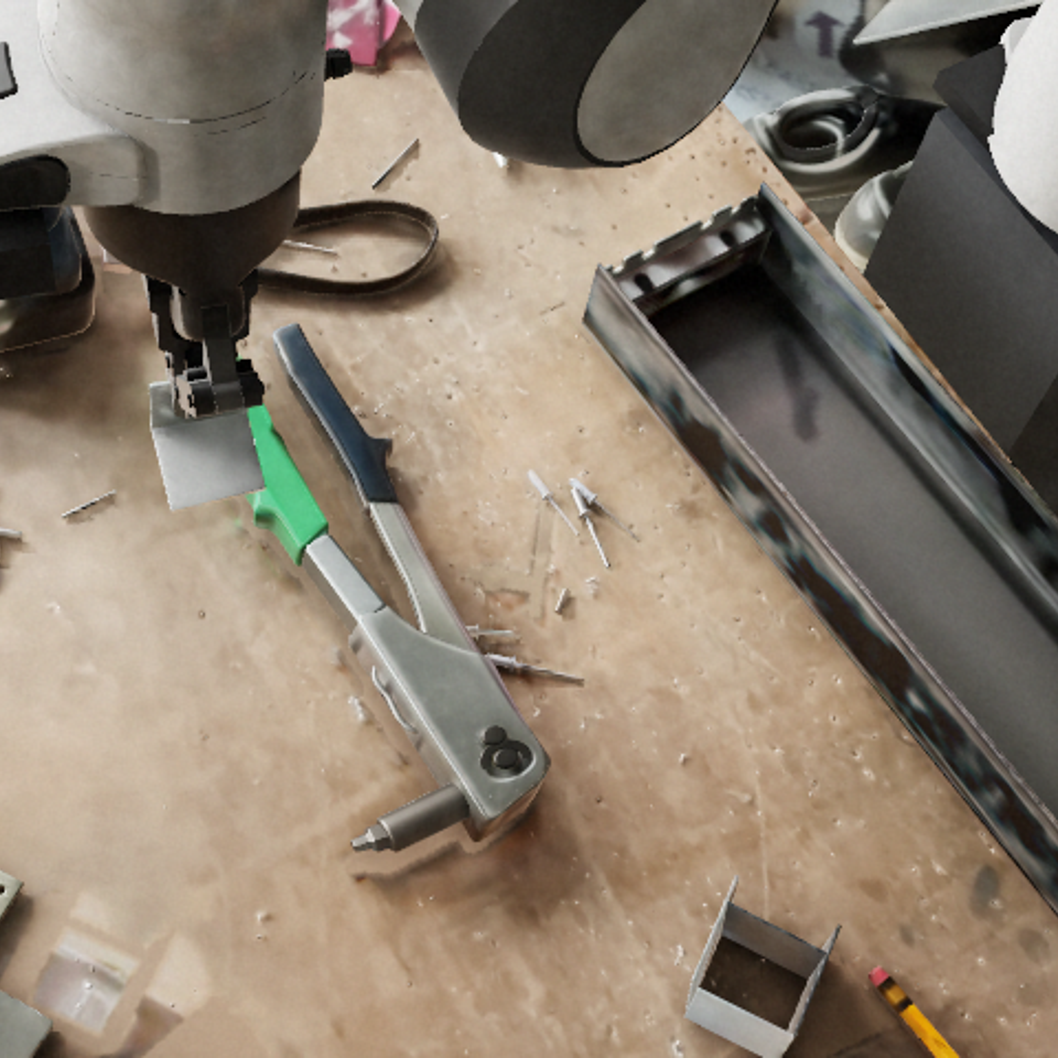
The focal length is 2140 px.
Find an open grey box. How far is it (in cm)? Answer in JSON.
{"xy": [730, 920], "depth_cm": 88.1}
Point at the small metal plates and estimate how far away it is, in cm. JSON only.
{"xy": [221, 472], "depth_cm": 85.4}
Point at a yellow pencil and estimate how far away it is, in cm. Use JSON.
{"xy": [937, 1048], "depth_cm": 87.5}
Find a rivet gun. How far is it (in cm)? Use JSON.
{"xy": [457, 679], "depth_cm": 90.8}
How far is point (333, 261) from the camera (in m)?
1.04
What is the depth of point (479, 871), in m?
0.90
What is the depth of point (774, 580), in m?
0.98
